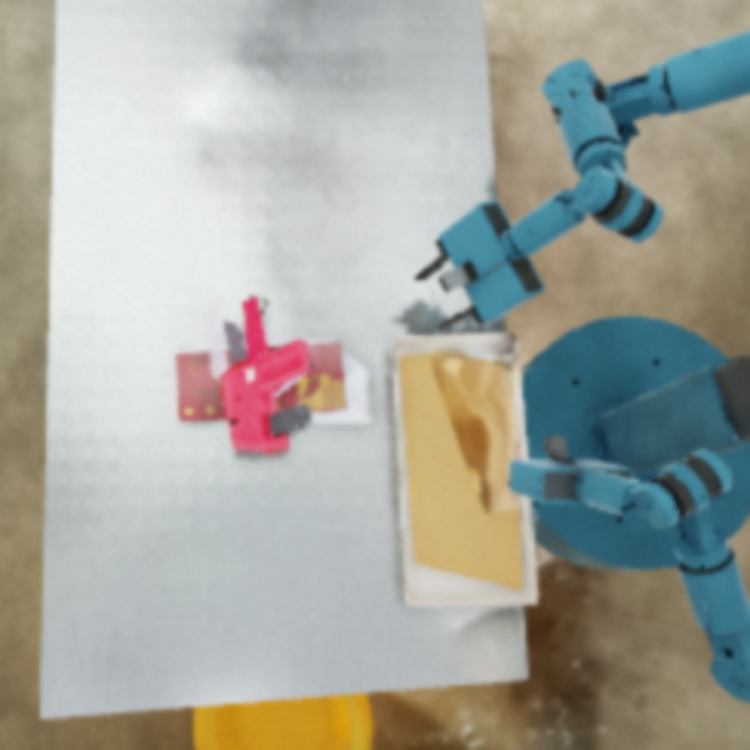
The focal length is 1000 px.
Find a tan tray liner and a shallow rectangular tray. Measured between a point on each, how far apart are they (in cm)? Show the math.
Tan tray liner: at (450, 490), depth ~ 150.3 cm
Shallow rectangular tray: at (465, 594), depth ~ 147.0 cm
Difference in the image plane ~ 15.0 cm
Depth difference = 150.3 - 147.0 = 3.3 cm
Distance = sqrt(difference in the image plane**2 + depth difference**2) = sqrt(15.0**2 + 3.3**2) = 15.4 cm
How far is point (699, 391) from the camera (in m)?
1.688
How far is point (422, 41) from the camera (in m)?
1.692
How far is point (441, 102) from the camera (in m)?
1.668
